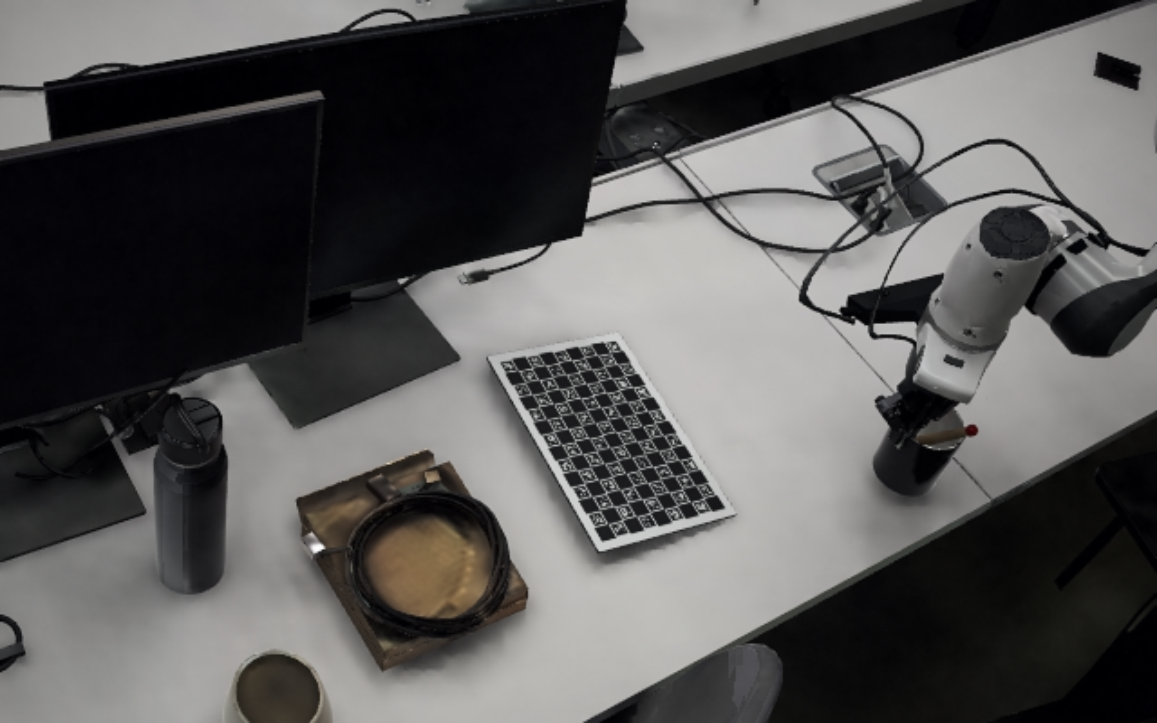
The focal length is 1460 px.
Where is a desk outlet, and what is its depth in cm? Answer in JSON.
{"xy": [870, 174], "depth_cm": 221.0}
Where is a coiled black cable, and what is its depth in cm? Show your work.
Location: (413, 499)
Opposite edges: (376, 509), (487, 619)
Span in the image = sqrt((487 - 376)**2 + (619 - 509)**2) = 156 px
True span ~ 17.3 cm
Distance = focal length * true span / span in the image = 1460 * 17.3 / 156 = 161.9 cm
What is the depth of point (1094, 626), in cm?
265.4
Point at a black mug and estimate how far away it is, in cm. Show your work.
Location: (904, 472)
Opposite edges: (873, 458), (945, 468)
Span in the image = sqrt((945 - 873)**2 + (468 - 458)**2) = 73 px
True span ~ 8.9 cm
Distance = focal length * true span / span in the image = 1460 * 8.9 / 73 = 178.0 cm
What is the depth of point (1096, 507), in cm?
284.3
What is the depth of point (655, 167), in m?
2.114
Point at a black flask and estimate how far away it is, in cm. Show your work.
Location: (194, 512)
Opposite edges: (154, 493), (227, 493)
Span in the image = 227 - 154 = 73 px
True span ~ 6.8 cm
Distance = focal length * true span / span in the image = 1460 * 6.8 / 73 = 136.0 cm
